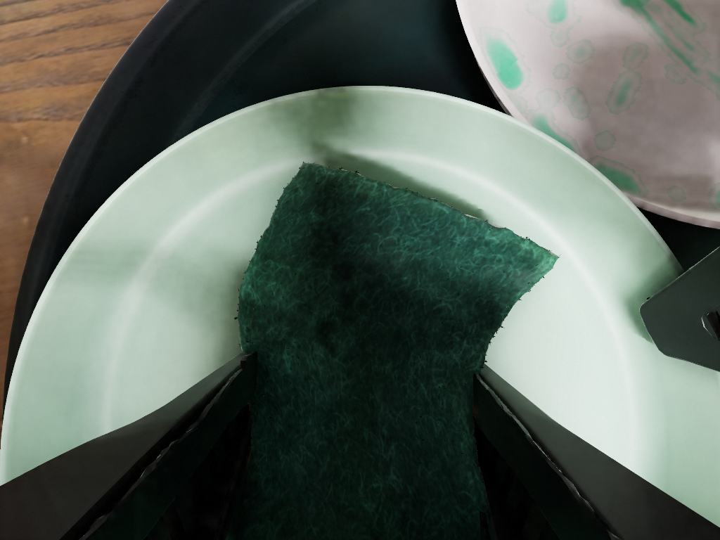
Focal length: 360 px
distance camera to the point at (184, 97) (centimeters): 13
measured depth of the point at (377, 374) (centimeters): 8
the green kitchen sponge located at (365, 449) depth (centimeters): 8
viewer distance to the point at (697, 219) (centimeters): 10
the point at (285, 289) compared to the point at (458, 58), nearer: point at (285, 289)
camera depth of the point at (698, 163) (centimeters): 12
